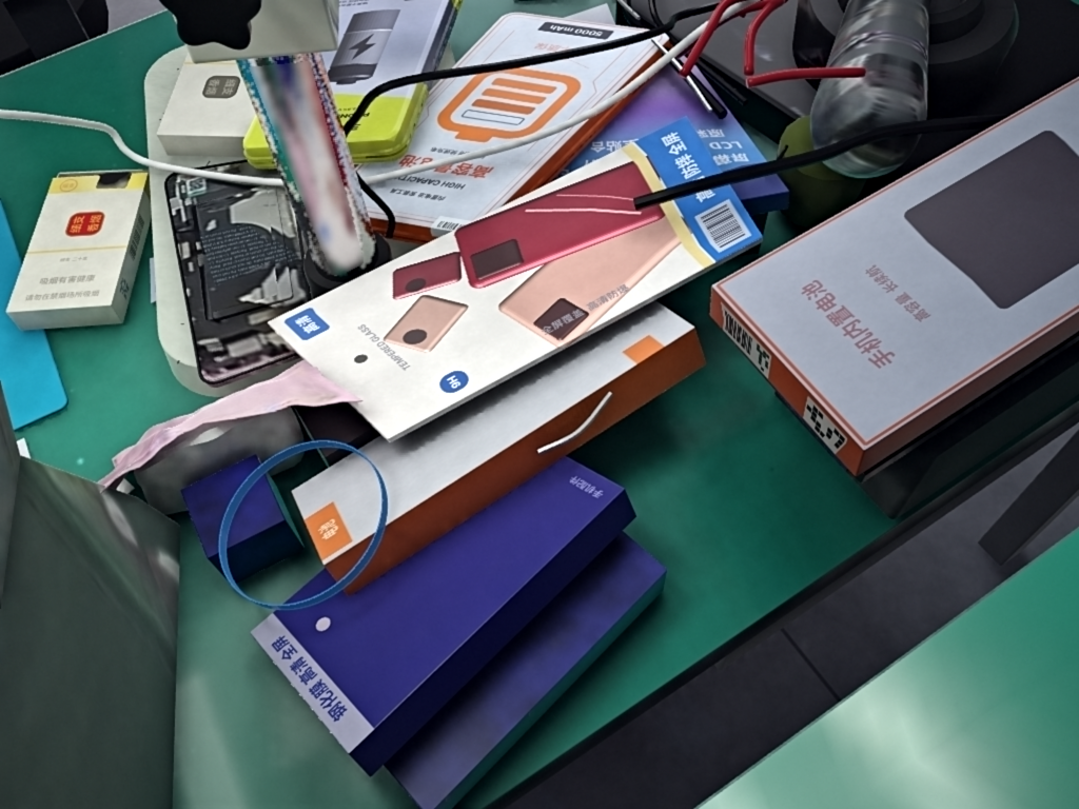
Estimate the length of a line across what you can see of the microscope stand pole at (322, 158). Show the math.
True size: about 3.2 cm
Opposite edges: (280, 175), (348, 149)
Size in the image = sqrt((348 - 280)^2 + (175 - 149)^2) = 73 px
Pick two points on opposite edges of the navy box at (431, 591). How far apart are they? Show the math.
True size: about 14.5 cm
Opposite edges: (309, 705), (573, 459)
Size in the image = sqrt((573 - 309)^2 + (705 - 459)^2) = 361 px
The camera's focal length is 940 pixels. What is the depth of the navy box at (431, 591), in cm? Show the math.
Distance from the camera = focal length * true size / size in the image = 940 * 14.5 / 361 = 37.8 cm
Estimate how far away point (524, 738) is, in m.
0.389
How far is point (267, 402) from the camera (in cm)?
40.8
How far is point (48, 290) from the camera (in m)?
0.501
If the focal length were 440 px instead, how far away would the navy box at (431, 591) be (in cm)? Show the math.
Distance from the camera = focal length * true size / size in the image = 440 * 14.5 / 361 = 17.7 cm
